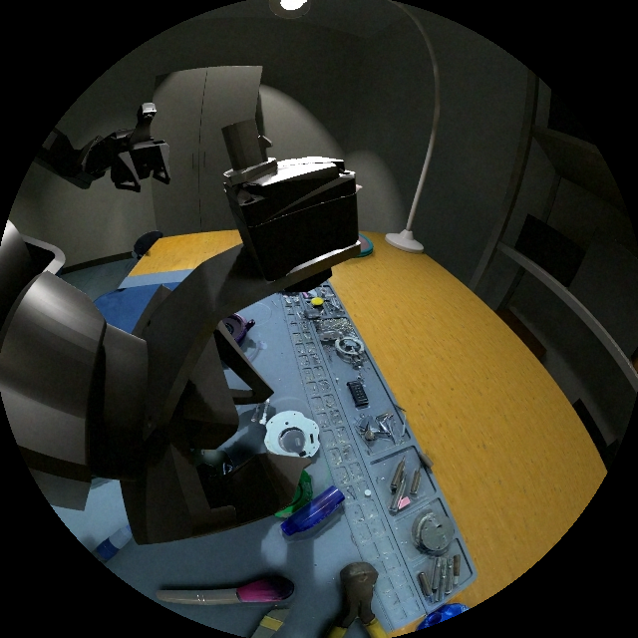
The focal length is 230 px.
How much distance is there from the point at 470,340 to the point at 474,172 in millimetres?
1165

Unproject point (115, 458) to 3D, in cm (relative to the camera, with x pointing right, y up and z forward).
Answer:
(-5.7, -3.9, 3.5)

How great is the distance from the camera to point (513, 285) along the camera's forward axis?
0.755 metres

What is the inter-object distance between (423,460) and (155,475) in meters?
0.161

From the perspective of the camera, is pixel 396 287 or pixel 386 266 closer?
pixel 396 287

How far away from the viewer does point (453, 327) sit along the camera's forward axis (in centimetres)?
27.4

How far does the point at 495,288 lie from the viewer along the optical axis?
34.16 inches

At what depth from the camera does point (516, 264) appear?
2.402 feet

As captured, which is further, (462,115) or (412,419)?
(462,115)

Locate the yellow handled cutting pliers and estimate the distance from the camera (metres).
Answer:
(357, 570), 0.067 metres

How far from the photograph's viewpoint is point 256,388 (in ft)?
0.463

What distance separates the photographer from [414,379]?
7.82 inches

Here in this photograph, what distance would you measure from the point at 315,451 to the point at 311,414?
0.032 m

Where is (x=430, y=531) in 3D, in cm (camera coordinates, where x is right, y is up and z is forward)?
(7.1, -13.6, 8.5)

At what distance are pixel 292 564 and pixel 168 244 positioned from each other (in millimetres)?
496

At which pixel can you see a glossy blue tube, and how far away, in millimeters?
(333, 499), 101 millimeters

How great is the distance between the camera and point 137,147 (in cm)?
20.0

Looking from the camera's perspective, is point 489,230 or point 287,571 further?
point 489,230

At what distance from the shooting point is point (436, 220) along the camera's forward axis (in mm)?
1176
